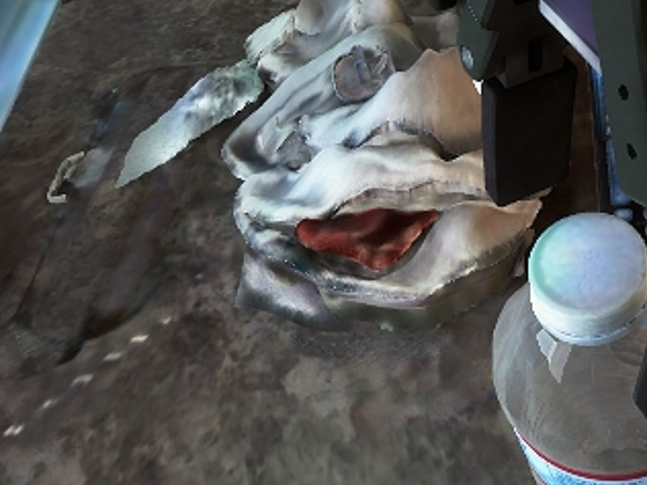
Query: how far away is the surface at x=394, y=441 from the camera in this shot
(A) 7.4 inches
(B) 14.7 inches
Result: (B)
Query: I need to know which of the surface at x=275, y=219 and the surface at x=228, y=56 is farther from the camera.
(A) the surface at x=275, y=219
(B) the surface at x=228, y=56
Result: (B)
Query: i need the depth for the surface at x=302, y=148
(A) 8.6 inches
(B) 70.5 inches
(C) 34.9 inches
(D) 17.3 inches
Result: (D)
